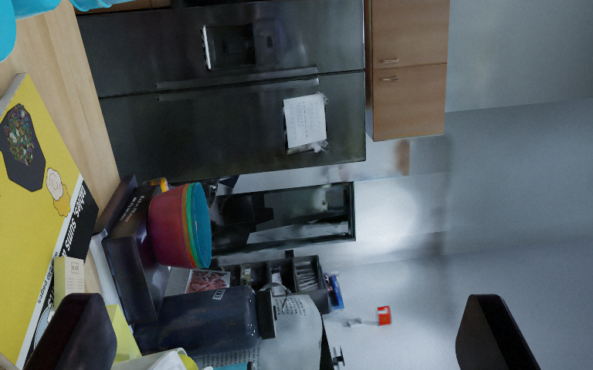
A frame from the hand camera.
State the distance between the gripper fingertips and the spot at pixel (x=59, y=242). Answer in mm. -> 408 mm
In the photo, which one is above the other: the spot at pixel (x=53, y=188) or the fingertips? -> the spot at pixel (x=53, y=188)
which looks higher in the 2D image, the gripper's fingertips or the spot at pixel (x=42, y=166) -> the spot at pixel (x=42, y=166)
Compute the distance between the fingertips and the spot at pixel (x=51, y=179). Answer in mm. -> 412 mm
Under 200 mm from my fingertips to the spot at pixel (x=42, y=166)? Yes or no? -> no
